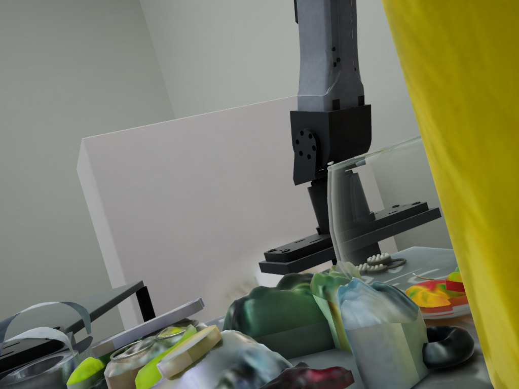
the black ring at [442, 345] width (real) ... 1.6 centimeters
the pale yellow tag at [210, 337] camera distance ... 17.0 centimeters
depth to the pale blue chunk at [399, 337] ... 14.2 centimeters
